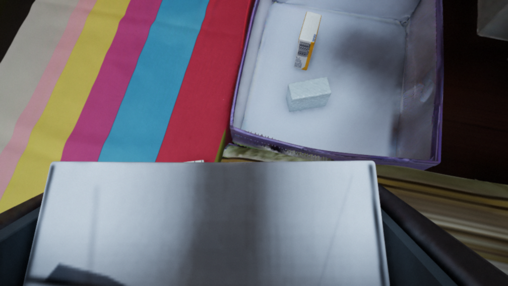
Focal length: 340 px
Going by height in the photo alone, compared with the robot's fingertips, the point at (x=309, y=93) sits higher.
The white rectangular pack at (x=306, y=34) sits 17 inches from the gripper's fingertips.
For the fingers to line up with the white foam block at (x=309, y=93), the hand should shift 3 inches right.
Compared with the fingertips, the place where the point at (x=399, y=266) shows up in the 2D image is lower.
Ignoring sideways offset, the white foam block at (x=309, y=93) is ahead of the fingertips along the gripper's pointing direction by 16 inches.
